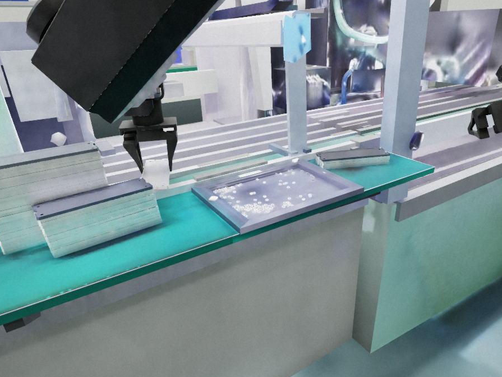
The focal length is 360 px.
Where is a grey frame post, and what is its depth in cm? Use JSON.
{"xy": [409, 13], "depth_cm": 80.3}
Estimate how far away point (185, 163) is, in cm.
89.1
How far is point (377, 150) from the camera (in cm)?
87.9
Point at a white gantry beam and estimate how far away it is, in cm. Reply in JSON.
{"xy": [240, 30], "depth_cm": 79.0}
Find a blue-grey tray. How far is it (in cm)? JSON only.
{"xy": [337, 190], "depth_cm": 72.0}
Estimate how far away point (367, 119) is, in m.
1.19
